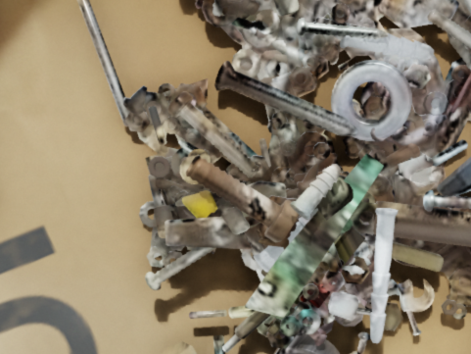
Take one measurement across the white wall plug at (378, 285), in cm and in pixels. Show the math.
Real span ~ 4.0 cm
Edge pixels: (372, 340), (387, 208)
Apparent span = sqrt((387 - 372)**2 + (340 - 208)**2) = 133 px
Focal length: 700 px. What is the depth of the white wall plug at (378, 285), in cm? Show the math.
Depth = focal length * real span / apparent span = 700 * 4.0 / 133 = 21.1 cm
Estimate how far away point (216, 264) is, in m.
0.221
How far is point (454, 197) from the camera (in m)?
0.202
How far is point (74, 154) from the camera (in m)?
0.213
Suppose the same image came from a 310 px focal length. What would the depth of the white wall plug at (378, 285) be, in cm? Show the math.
Depth = focal length * real span / apparent span = 310 * 4.0 / 133 = 9.3 cm
